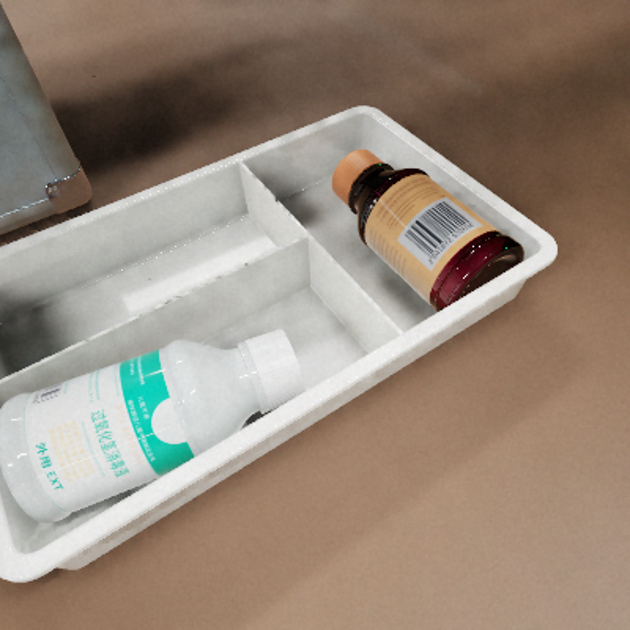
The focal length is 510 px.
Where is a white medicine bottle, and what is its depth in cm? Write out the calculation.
Pixel: (52, 449)
Opposite edges: (110, 365), (149, 480)
Apparent size = √((149 − 110)² + (480 − 365)²) = 121 px
Real size ≈ 4.1 cm
Depth = focal length × real size ÷ apparent size = 510 × 4.1 ÷ 121 = 17.3 cm
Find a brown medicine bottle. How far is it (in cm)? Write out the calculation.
Pixel: (437, 254)
Opposite edges: (392, 269), (458, 200)
Apparent size = √((458 − 392)² + (269 − 200)²) = 95 px
Real size ≈ 4.1 cm
Depth = focal length × real size ÷ apparent size = 510 × 4.1 ÷ 95 = 22.0 cm
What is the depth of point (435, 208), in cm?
21.6
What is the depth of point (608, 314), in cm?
24.0
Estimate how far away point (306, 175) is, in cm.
28.9
